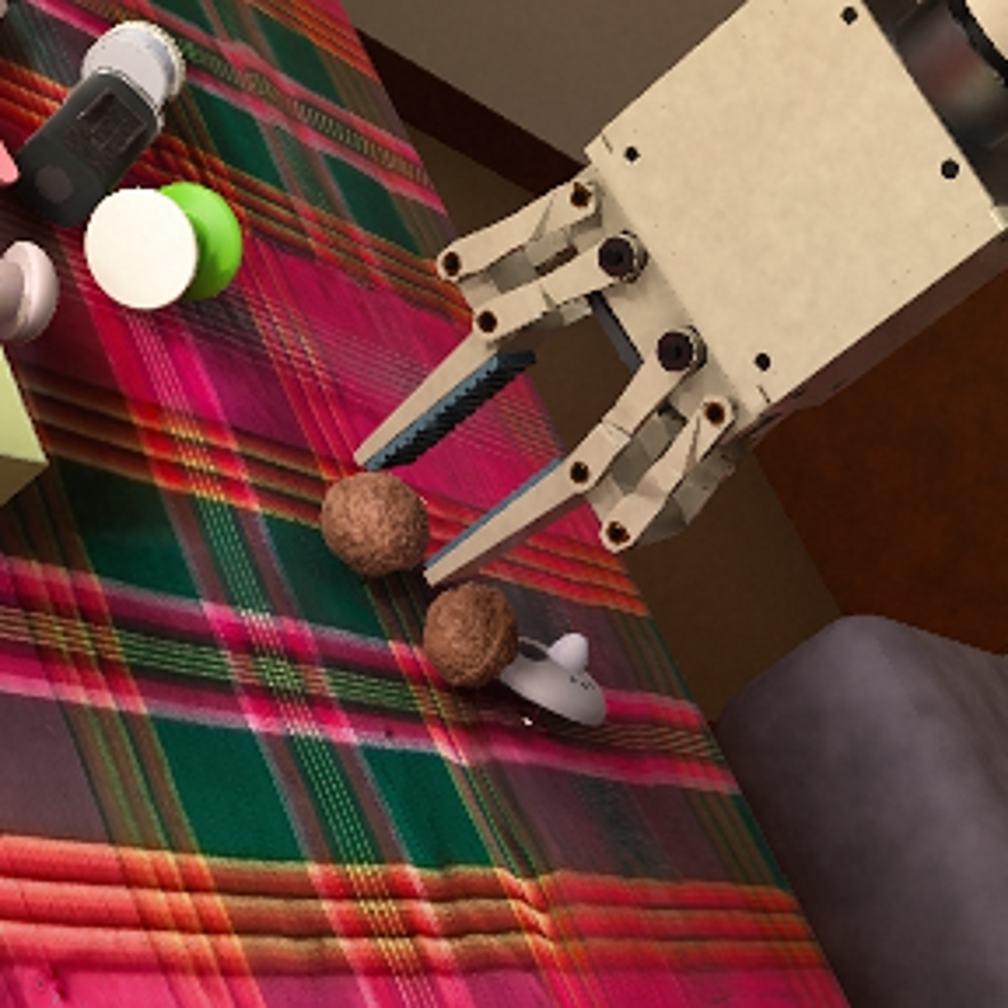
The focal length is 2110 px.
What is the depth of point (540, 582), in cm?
73.3
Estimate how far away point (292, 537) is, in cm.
61.5
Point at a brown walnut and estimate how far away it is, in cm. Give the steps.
Position in the image: (379, 540)
Endpoints: (322, 525), (430, 525)
Apparent size = 430 − 322 = 108 px
Physical size ≈ 3.1 cm
Distance from the camera = focal length × physical size ÷ apparent size = 2110 × 3.1 ÷ 108 = 60.6 cm
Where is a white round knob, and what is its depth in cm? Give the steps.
Position in the image: (12, 306)
Endpoints: (3, 257), (40, 332)
Apparent size = √((40 − 3)² + (332 − 257)²) = 84 px
Physical size ≈ 2.1 cm
Distance from the camera = focal length × physical size ÷ apparent size = 2110 × 2.1 ÷ 84 = 52.8 cm
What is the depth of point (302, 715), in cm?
56.1
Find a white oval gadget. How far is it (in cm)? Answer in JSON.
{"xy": [554, 680], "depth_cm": 64.2}
